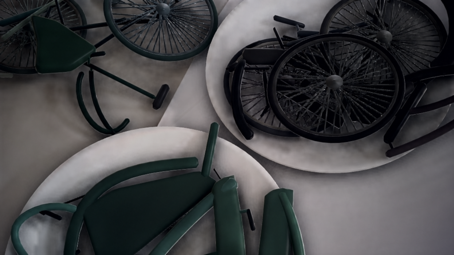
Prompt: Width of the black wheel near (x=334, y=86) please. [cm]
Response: Best guess: 6.7cm.

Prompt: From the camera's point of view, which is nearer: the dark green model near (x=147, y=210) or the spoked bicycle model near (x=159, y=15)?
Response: The dark green model is nearer.

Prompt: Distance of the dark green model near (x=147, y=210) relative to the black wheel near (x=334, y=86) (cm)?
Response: They're about 10.7cm apart.

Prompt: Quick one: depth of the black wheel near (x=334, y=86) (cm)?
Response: Roughly 29.4cm from the viewpoint.

